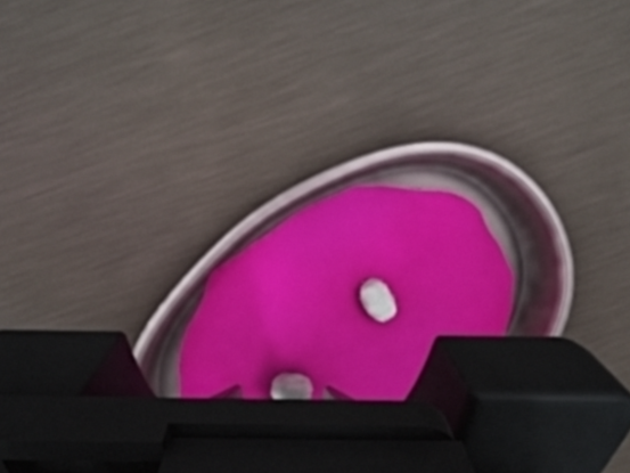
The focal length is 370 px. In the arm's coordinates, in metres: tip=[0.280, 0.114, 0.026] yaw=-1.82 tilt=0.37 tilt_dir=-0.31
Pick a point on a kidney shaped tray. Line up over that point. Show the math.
Kidney shaped tray: at (537, 280)
Going straight down, the gripper lands at: (282, 385)
Gap right in the picture ≈ 0.111 m
Gap up in the picture ≈ 0.046 m
Picture right, in the arm's axes = (cos(yaw), sin(yaw)) = (cos(-1.82), sin(-1.82)) = (-0.247, -0.969)
Picture up, in the arm's axes = (-sin(yaw), cos(yaw)) = (0.969, -0.247)
Move = gap right · picture right + gap up · picture up = 0.111 · (-0.247, -0.969) + 0.046 · (0.969, -0.247) = (0.017, -0.119) m
Target = tip + move = (0.280, 0.114) + (0.017, -0.119) = (0.297, -0.005) m
Distance to move = √(0.017² + (-0.119)²) = 0.120 m
Lined up already (within 0.02 m)? 0.120 ≥ 0.02, so no
